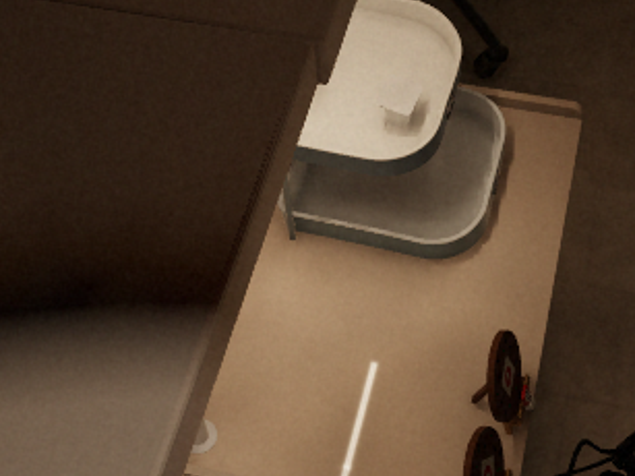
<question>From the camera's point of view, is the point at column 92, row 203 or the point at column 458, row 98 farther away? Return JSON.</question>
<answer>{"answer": "point at column 458, row 98"}</answer>
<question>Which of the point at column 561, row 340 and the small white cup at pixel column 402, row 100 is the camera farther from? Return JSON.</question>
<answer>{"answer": "point at column 561, row 340"}</answer>
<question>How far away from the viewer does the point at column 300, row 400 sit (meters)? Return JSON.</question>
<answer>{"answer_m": 1.78}</answer>
